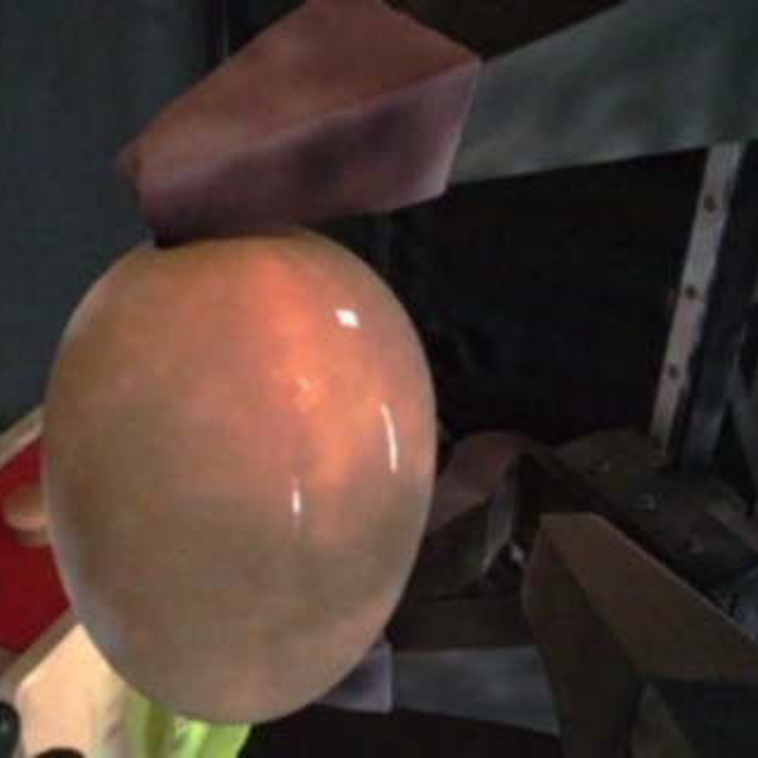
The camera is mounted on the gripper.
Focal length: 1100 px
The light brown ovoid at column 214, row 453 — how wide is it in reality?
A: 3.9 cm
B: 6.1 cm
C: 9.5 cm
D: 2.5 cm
A
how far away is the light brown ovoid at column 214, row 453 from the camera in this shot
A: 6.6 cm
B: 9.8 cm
B
